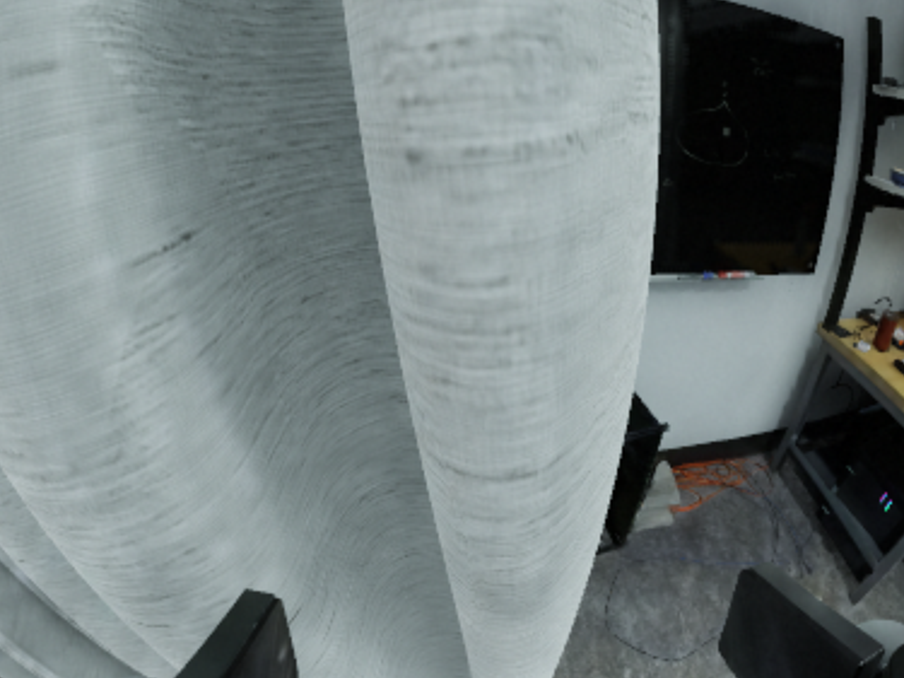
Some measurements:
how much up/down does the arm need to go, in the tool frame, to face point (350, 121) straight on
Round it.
Up by 13 centimetres
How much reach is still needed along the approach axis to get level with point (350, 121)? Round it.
7 centimetres
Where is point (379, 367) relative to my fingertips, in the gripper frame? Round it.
Left by 5 centimetres, up by 4 centimetres and forward by 12 centimetres
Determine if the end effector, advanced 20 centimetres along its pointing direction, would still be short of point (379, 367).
No
